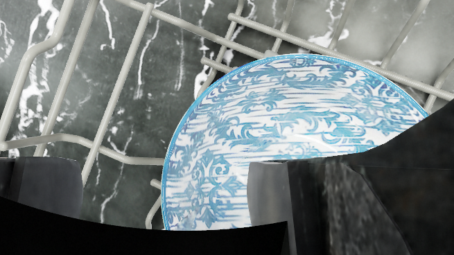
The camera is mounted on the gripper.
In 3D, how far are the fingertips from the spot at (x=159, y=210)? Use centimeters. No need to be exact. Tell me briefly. 16 cm from the fingertips.
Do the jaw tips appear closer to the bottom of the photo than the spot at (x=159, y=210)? No.
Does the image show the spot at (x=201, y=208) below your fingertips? Yes.
